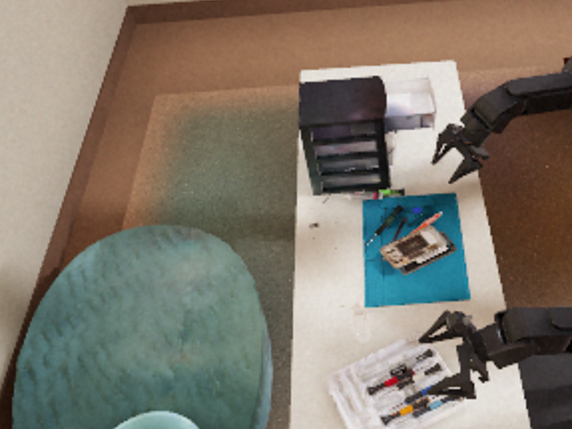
Query: Less than 0.58 meters from the camera: is that where the white tool tray at [369, 368] is? Yes or no?
Result: no
Query: What's the as-the-crow-flies distance from the white tool tray at [369, 368] to the phone back cover at [425, 244], in m?
Result: 0.34
Query: Is it the phone back cover at [425, 244] or pixel [162, 336] that's closer to the camera?
Result: phone back cover at [425, 244]
Query: Checking: how far is pixel [126, 294] from pixel [481, 52], in m?
Result: 1.94
Query: Is it pixel [437, 82] or pixel [126, 272] that's farther from the camera?
Result: pixel [126, 272]
Query: What distance is there between pixel [162, 336] and pixel [146, 274], in m?
Result: 0.28
